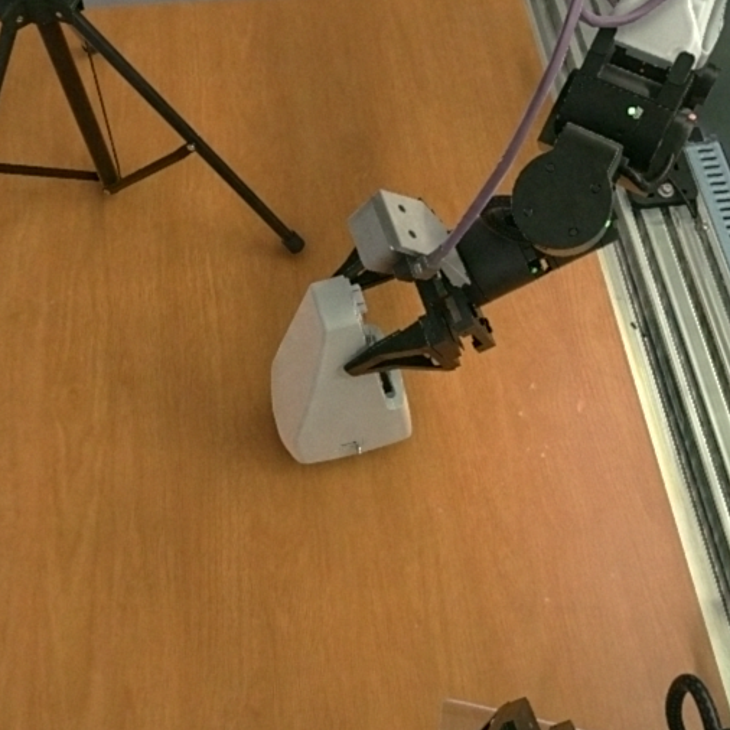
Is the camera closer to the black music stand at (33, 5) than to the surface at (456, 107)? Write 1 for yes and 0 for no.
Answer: 1
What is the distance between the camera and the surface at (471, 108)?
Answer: Estimated at 94.5 centimeters.
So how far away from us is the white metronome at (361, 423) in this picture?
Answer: It's roughly 69.3 centimeters from the lens.
